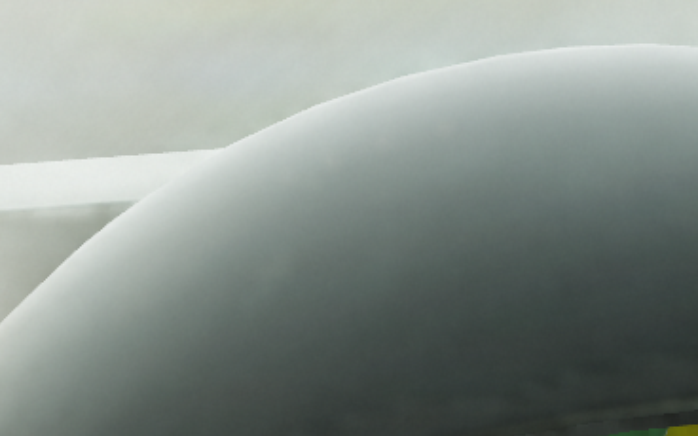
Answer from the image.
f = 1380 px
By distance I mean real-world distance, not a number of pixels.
The Euclidean distance from the point at (399, 90) to the point at (306, 203) measures 2.4 centimeters.
The distance between the lens and the point at (450, 160) is 10.2 centimeters.
The image puts the point at (623, 268) at a depth of 8.6 centimeters.
